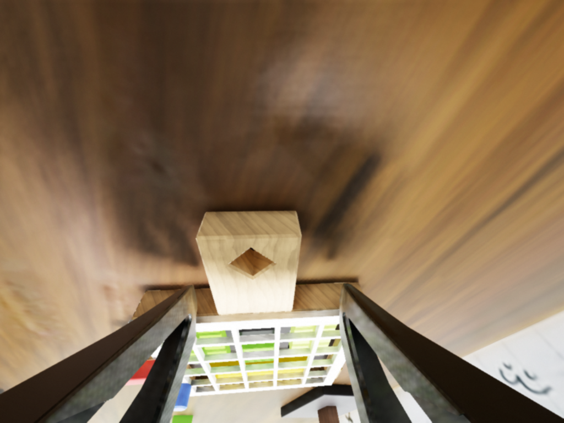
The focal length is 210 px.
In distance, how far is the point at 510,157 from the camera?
8.4cm

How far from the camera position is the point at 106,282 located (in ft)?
0.372

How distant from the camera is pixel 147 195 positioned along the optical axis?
0.273ft

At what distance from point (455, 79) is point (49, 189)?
14.9 cm

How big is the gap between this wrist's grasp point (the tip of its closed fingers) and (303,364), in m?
0.099

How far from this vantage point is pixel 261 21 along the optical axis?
2.15 inches

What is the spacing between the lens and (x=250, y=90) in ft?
0.210

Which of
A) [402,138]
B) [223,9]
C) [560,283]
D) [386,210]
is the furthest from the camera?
[560,283]

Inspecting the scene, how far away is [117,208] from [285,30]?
0.090 m

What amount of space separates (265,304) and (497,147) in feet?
0.399

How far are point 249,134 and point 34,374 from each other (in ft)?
0.941

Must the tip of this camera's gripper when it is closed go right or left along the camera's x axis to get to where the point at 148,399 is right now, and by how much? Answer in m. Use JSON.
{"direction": "left", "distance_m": 0.038}

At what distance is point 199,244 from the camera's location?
77 mm

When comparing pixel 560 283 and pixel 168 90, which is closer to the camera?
pixel 168 90

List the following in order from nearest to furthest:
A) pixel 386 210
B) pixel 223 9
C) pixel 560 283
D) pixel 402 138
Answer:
pixel 223 9, pixel 402 138, pixel 386 210, pixel 560 283

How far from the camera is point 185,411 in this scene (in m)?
0.292

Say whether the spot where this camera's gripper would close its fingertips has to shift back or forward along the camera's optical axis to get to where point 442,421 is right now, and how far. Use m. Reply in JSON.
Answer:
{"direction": "back", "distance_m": 0.054}

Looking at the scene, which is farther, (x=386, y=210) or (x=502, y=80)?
(x=386, y=210)

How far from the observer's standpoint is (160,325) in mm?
66

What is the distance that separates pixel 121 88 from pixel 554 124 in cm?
15.1

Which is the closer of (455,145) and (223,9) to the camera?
(223,9)

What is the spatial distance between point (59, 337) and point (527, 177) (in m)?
0.290

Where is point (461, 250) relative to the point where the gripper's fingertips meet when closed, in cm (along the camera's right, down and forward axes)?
(11.0, -1.7, 2.3)

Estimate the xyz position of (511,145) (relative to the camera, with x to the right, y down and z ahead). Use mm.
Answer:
(91, -26, 81)

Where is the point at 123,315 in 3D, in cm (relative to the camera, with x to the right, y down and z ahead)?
(-10.4, 6.8, 13.5)

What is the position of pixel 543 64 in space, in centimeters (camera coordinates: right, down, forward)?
(8.3, -4.7, 6.5)

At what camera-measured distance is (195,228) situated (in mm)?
95
